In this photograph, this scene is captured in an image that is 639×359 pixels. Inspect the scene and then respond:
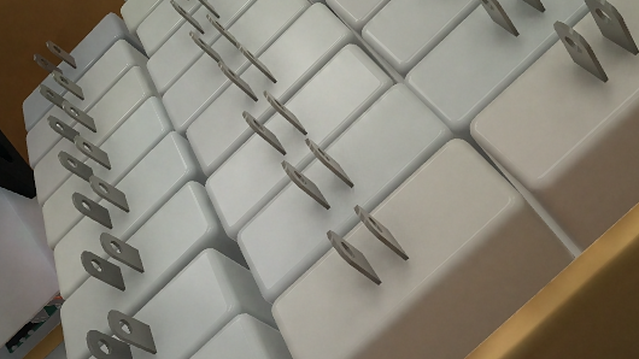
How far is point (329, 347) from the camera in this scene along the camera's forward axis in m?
0.131

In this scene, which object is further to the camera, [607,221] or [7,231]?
[7,231]

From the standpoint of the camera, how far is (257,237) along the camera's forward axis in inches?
6.19

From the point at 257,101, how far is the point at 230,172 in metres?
0.021

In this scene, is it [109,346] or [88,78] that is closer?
[109,346]

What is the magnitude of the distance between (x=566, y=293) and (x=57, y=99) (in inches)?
8.12

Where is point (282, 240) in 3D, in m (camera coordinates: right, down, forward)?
(-0.008, 0.013, 0.152)

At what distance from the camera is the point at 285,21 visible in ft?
0.635

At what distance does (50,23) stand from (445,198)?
267 mm

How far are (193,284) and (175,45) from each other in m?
0.092

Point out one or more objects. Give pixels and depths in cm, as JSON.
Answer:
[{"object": "finished white charger", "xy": [273, 146], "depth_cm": 16.3}]

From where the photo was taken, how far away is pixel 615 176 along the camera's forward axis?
128 mm

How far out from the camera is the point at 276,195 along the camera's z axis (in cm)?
16.1

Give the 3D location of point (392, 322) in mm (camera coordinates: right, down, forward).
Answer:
(13, 25, 127)

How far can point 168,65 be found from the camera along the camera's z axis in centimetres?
22.1

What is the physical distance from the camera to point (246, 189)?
0.168 meters

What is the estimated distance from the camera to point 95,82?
246 mm

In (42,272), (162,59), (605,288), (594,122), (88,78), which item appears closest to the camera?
(605,288)
